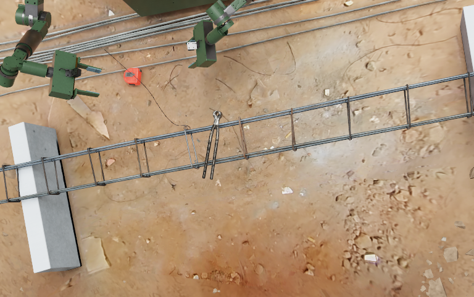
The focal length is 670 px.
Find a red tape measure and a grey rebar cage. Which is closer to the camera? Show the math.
Red tape measure: at (137, 73), depth: about 278.3 cm
Grey rebar cage: at (424, 122), depth: about 223.3 cm
Depths: 223.3 < 278.3
Closer to the camera: grey rebar cage
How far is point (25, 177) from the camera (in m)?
2.656
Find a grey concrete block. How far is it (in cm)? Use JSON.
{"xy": [55, 217], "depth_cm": 269.1}
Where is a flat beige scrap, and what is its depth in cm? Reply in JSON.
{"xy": [95, 123], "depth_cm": 283.2}
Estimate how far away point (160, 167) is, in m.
2.726
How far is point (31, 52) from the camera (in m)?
2.305
